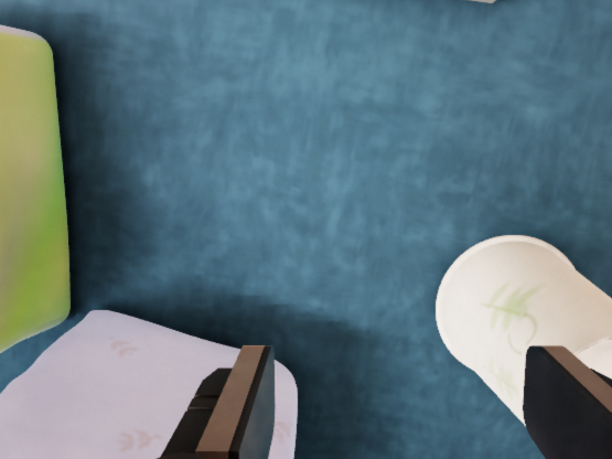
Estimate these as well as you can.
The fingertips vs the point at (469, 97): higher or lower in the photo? The fingertips are lower in the photo.
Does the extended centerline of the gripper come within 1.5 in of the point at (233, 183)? no
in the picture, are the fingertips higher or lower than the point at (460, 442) In the picture, the fingertips appear higher than the point at (460, 442).
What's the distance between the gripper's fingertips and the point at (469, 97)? About 6 in from the point at (469, 97).
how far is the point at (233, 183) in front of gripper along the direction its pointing Roughly 4 in.
